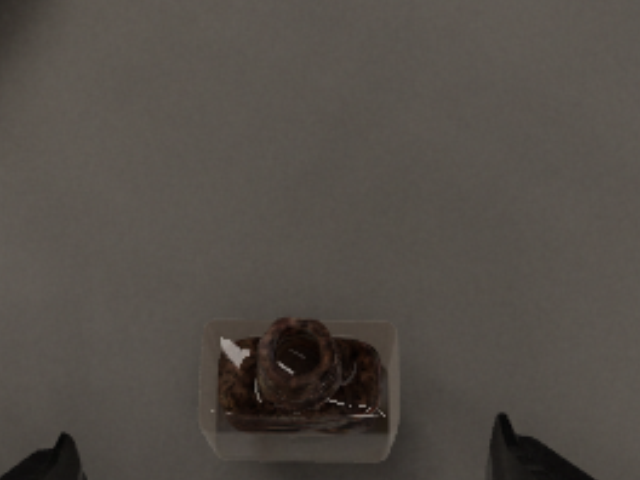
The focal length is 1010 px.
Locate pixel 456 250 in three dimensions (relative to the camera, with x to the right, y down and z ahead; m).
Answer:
(0.029, 0.002, 0.214)

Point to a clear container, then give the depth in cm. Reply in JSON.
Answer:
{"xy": [328, 372], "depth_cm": 15.8}

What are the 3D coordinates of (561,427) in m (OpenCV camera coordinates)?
(0.048, 0.038, 0.200)

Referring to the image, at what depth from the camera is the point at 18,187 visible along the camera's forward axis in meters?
0.220

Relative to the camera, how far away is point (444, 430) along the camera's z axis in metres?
0.200

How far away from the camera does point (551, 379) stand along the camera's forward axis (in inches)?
8.01

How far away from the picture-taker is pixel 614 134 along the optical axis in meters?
0.224

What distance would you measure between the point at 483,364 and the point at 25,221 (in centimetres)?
10.1

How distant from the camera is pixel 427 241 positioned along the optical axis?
0.705ft

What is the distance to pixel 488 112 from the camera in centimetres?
22.6

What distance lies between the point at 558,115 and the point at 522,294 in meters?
0.043

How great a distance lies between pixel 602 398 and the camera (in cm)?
20.2

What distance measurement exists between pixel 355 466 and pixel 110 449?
0.159ft

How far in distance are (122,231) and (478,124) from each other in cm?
8.1

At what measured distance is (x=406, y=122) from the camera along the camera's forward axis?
0.225 meters
